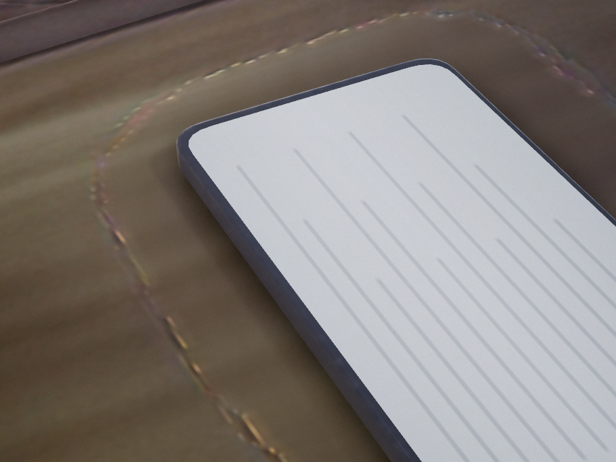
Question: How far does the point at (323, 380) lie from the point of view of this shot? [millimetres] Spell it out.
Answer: Three hundred twenty-nine millimetres

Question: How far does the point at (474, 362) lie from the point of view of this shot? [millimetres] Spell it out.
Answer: Three hundred seventeen millimetres

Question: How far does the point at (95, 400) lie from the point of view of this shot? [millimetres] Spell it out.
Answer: Three hundred twenty-eight millimetres

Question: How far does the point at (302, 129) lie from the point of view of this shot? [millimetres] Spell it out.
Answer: Three hundred eighty-five millimetres

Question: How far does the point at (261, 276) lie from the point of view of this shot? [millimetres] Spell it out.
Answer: Three hundred forty-nine millimetres

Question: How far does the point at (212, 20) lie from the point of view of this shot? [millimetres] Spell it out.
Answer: Four hundred forty-seven millimetres

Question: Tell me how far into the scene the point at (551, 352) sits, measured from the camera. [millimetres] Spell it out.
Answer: Three hundred eighteen millimetres

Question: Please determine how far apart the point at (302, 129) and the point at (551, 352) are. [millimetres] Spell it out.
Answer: Ninety-five millimetres

